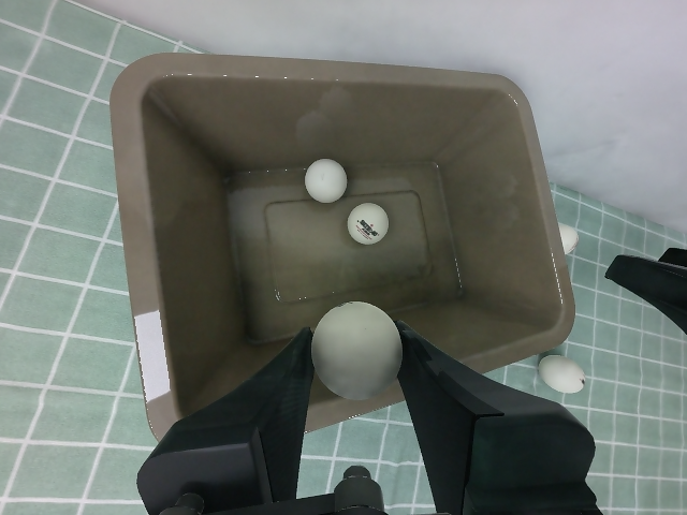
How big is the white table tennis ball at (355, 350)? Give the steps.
Real span ≈ 3.7 cm
Opposite edges: (311, 350), (402, 350)
Apparent span = 402 - 311 = 91 px
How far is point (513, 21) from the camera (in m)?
0.161
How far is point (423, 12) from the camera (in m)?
0.166
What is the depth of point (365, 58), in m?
0.206
